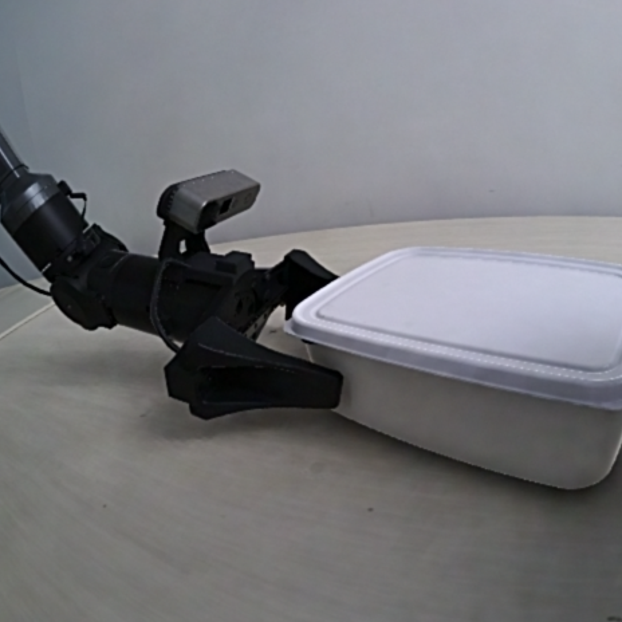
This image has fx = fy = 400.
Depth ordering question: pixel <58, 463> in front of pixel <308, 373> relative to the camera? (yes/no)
No.
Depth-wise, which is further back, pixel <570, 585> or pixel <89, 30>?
pixel <89, 30>
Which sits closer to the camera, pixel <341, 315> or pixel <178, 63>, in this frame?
pixel <341, 315>
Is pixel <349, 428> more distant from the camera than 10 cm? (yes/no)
Yes.
